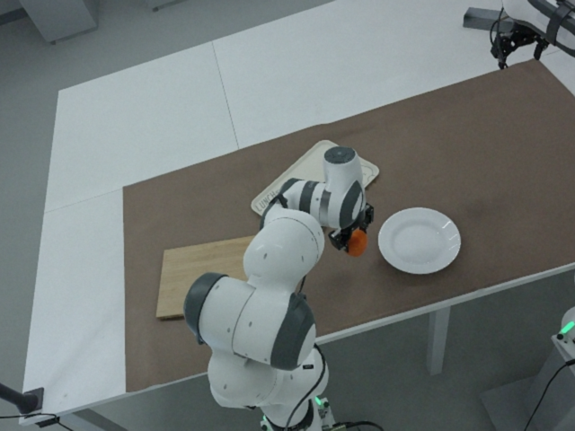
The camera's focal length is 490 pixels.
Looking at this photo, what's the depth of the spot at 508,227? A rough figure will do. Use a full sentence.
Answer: The depth of the spot at 508,227 is 1.4 m.
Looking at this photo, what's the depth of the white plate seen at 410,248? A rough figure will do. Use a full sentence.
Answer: The white plate seen at 410,248 has a depth from the camera of 1.4 m.
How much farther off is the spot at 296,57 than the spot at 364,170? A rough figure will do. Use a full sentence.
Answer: Compared with the spot at 364,170, the spot at 296,57 is farther from the lens by 0.5 m.
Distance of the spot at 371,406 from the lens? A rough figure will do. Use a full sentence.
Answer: The spot at 371,406 appears at a camera distance of 1.9 m.
